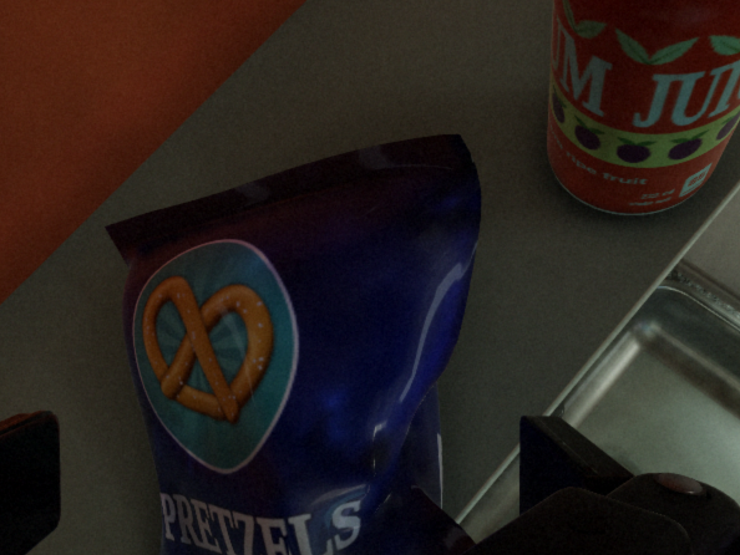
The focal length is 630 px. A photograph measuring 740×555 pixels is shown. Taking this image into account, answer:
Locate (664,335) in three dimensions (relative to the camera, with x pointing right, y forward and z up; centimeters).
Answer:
(36.7, 78.5, -7.2)

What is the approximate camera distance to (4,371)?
256mm

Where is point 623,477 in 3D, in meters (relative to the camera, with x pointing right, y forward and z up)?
(0.033, 0.082, -0.026)

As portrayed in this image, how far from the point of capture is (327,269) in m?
0.154

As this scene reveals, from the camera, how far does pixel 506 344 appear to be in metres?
0.213

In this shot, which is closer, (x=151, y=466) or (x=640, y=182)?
(x=640, y=182)

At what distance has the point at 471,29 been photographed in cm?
26.4

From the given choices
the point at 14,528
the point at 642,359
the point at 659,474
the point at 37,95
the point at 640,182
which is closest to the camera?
the point at 659,474

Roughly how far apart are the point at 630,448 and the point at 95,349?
0.689 meters

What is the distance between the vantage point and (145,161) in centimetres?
28.0

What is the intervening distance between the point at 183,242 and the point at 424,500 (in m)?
0.100

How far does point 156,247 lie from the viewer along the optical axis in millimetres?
197

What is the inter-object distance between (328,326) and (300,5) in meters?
0.197

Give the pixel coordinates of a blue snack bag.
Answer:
(329,291)

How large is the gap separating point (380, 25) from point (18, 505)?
0.777 ft

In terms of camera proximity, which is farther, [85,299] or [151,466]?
[85,299]

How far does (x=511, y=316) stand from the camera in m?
0.216

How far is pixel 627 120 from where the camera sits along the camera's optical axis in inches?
6.58
